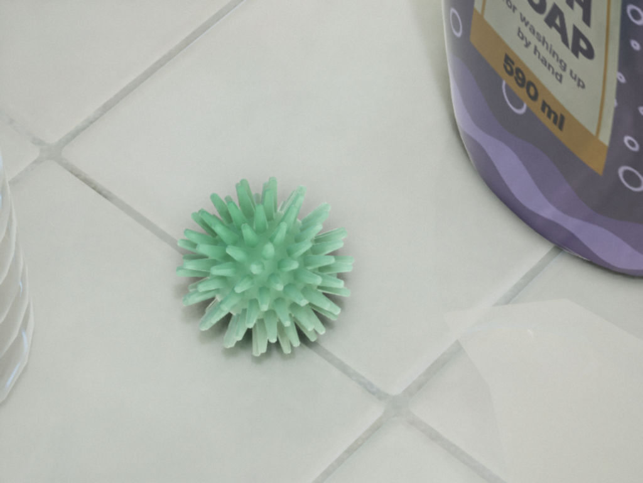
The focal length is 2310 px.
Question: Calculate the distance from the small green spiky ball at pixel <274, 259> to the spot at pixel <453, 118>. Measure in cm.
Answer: 8.1

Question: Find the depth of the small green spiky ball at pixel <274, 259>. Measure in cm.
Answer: 50.7

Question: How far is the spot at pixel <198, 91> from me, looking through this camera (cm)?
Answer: 57.5

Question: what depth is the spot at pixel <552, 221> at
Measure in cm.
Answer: 53.6

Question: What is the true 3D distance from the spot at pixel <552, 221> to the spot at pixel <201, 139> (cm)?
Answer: 9.0

